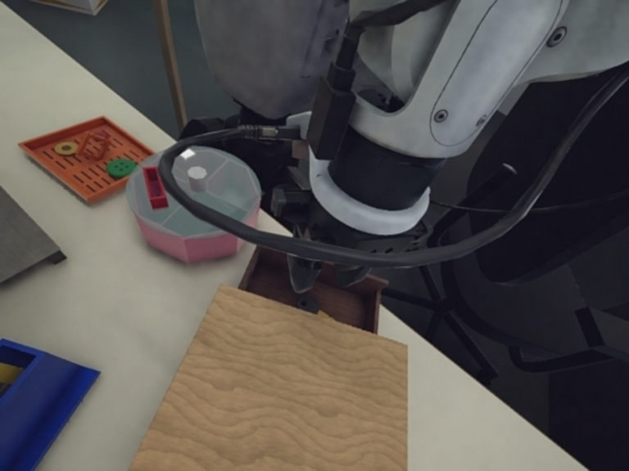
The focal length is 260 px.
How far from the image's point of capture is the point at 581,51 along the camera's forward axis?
83 mm

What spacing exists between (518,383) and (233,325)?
145.6cm

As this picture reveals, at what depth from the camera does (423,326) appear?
3.825 feet

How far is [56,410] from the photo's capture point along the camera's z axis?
179 mm

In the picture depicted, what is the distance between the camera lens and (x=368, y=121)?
91 millimetres

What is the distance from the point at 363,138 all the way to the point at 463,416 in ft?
0.952

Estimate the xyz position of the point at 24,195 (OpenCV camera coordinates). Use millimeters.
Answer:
(-287, -39, 261)

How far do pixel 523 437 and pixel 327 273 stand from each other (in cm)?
25.2

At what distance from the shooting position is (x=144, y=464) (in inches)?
4.96

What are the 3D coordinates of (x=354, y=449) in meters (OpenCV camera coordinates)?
(0.023, 0.123, 0.151)

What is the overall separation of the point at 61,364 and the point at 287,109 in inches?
14.59

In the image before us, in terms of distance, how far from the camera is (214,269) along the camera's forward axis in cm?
27.1

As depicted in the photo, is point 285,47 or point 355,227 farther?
point 285,47

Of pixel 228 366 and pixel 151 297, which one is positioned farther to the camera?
pixel 151 297

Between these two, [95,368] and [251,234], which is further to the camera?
[95,368]

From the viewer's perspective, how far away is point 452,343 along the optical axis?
1.156 meters

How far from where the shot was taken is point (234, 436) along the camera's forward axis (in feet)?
0.461

